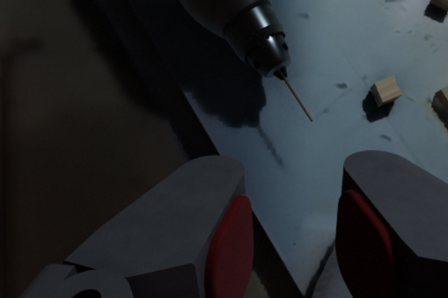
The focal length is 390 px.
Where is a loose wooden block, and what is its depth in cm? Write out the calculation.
Location: (387, 88)
Edges: (373, 96), (397, 86)
Size in the image = sqrt((397 - 373)^2 + (96 - 86)^2) = 26 px
Actual size: about 1.2 cm
Depth = focal length * actual size / size in the image = 390 * 1.2 / 26 = 18.0 cm
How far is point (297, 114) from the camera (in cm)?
19.6
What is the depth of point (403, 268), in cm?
8.3
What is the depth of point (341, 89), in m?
0.20
